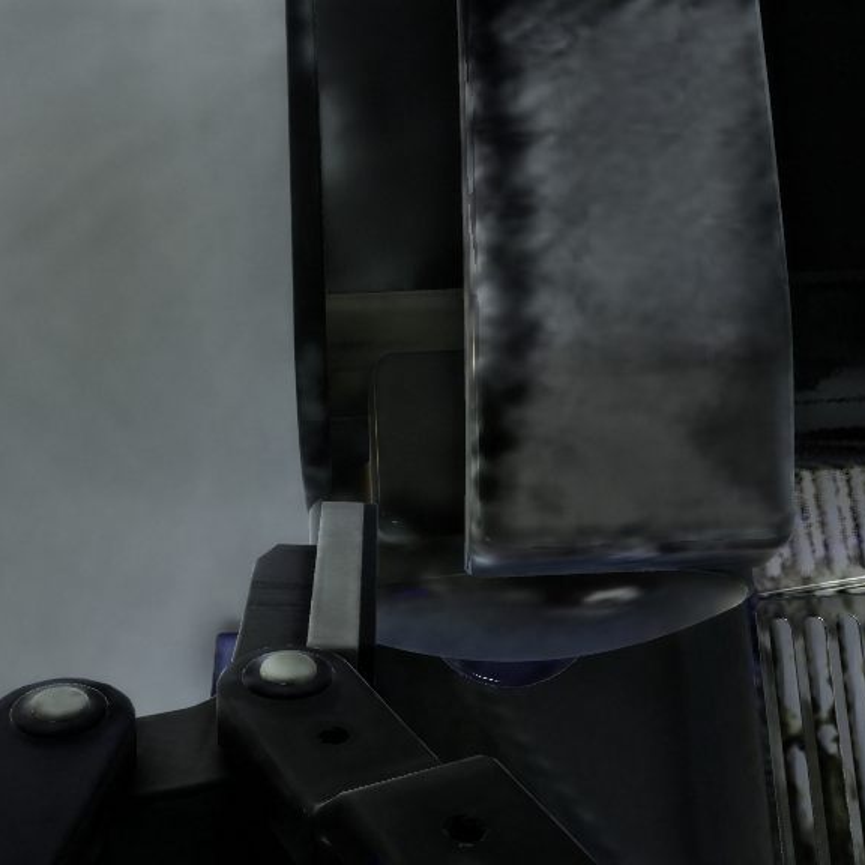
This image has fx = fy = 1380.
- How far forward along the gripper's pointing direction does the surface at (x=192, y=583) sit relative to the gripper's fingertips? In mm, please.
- About 223 mm, forward only.
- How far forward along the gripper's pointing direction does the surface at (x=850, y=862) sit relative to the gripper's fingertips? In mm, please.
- About 115 mm, forward only.
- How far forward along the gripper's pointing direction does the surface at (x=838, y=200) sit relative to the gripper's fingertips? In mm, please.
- About 36 mm, forward only.
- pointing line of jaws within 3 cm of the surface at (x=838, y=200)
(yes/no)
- no
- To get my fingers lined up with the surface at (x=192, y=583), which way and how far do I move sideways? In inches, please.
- I'd say 3.4 in left.
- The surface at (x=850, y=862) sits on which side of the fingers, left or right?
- From what I can see, right.
